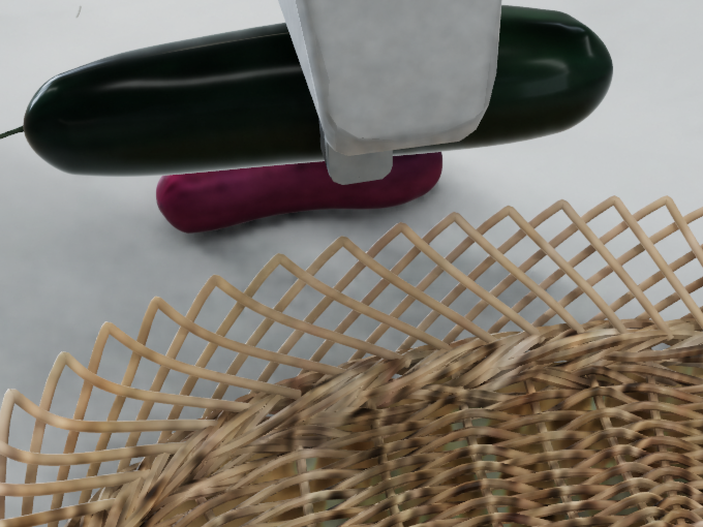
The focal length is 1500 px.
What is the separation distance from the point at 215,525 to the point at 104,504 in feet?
0.11

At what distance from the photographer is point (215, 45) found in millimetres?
419

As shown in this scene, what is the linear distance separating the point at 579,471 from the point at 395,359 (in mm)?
65

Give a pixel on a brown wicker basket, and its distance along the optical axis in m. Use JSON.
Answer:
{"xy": [634, 486], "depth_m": 0.446}

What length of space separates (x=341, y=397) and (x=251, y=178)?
0.424 ft

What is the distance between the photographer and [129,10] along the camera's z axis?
0.70 metres

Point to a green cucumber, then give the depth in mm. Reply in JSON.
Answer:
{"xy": [218, 118], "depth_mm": 413}

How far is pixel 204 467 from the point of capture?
436mm

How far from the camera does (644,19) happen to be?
26.95 inches

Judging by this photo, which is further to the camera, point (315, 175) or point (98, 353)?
point (315, 175)

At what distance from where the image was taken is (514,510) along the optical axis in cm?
44.6

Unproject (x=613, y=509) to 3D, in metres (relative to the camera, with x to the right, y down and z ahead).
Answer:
(0.077, 0.073, 0.441)

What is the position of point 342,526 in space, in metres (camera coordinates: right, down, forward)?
(-0.003, 0.077, 0.438)

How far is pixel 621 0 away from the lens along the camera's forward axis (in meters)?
0.70

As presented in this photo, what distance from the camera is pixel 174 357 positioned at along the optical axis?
0.44m

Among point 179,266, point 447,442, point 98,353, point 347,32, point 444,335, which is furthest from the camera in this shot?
point 179,266

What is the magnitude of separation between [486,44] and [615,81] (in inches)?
13.11

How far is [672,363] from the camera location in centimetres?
46.9

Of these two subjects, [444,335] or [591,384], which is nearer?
[591,384]
